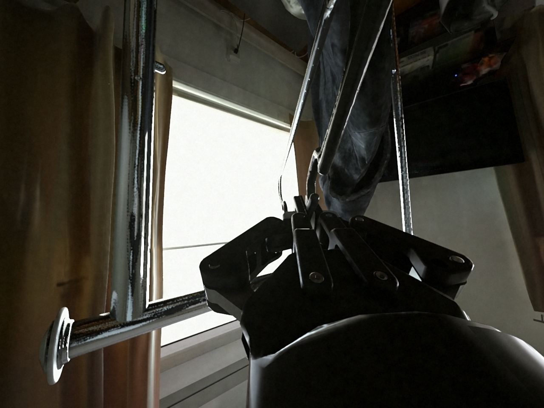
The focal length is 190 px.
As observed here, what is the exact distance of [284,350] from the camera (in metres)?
0.044

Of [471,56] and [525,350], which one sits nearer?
[525,350]

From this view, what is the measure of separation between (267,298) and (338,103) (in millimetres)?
82

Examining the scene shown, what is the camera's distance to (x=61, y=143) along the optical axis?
65.2cm

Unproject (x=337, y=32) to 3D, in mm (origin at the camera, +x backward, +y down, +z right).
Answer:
(-157, -144, 55)

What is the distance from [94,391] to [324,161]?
992 millimetres

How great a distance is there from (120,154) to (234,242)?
0.120 m

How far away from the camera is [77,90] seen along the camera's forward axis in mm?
683

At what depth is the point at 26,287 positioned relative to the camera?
60.5 cm

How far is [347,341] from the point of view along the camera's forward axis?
0.036 metres

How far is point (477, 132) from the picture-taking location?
1.329 m

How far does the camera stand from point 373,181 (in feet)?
0.803

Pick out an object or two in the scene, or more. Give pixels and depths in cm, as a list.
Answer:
- clothes rack [66,342]: 11.3 cm
- black hanger [360,29]: 5.8 cm

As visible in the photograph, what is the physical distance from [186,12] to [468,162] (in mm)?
2184

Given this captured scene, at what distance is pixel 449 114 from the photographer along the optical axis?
1413 mm

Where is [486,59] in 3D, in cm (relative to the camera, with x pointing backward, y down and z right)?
(-114.6, -89.1, 132.3)

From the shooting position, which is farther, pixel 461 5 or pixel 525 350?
pixel 461 5
